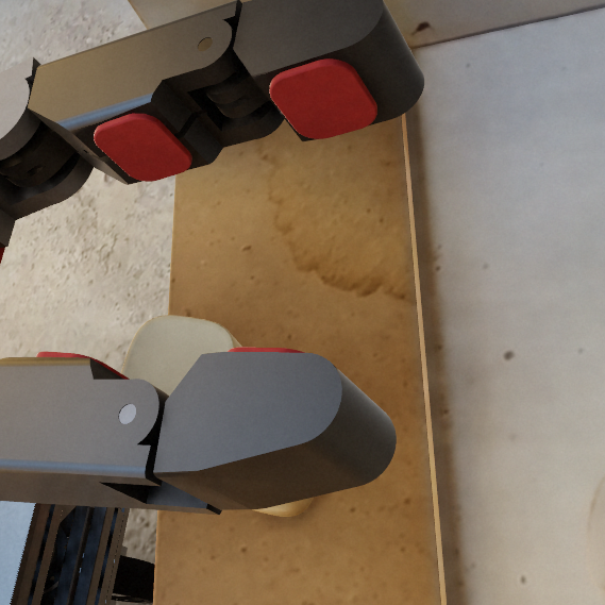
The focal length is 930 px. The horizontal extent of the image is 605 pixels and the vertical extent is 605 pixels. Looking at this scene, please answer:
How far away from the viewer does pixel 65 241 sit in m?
1.593

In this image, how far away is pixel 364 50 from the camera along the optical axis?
0.949 ft

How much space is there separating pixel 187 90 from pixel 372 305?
196 millimetres

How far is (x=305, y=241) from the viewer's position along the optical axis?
20.29 inches

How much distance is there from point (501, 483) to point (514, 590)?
0.050 meters

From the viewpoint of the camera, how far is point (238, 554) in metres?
0.451

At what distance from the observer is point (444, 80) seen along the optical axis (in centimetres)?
55.7

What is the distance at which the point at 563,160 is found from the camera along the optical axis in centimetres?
51.1

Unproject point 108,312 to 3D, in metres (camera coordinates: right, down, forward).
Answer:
(-0.313, 0.015, 1.503)

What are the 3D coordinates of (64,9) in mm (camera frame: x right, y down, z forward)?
(-470, -579, 1839)

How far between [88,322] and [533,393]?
114.2 centimetres

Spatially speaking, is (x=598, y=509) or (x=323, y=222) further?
(x=323, y=222)

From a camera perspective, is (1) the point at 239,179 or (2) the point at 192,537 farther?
(1) the point at 239,179

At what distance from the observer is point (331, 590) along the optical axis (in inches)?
16.96

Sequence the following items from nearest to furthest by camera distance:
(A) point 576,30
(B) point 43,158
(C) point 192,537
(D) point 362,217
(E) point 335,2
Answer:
(E) point 335,2, (B) point 43,158, (C) point 192,537, (D) point 362,217, (A) point 576,30

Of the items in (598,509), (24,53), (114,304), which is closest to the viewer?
(598,509)

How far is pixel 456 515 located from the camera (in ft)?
1.469

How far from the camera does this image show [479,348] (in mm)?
480

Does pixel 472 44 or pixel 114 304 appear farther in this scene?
pixel 114 304

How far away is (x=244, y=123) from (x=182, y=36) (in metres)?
0.037

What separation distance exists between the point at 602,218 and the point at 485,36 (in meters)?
0.144

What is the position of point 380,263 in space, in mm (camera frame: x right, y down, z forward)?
(41, -21, 496)

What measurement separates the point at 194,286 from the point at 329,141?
115 mm
